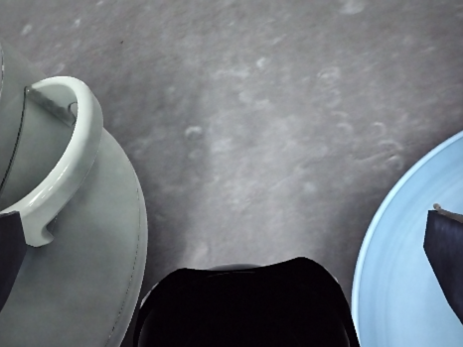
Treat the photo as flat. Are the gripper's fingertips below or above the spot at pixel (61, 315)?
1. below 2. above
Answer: 2. above
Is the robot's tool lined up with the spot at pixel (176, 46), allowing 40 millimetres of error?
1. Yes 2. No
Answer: 2. No
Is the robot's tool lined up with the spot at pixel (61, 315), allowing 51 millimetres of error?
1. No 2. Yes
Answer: 1. No
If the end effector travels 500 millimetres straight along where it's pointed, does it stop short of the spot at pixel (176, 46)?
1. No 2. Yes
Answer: 1. No
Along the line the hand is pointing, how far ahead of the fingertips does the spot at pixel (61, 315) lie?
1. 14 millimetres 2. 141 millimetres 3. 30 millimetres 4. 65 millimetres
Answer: 4. 65 millimetres
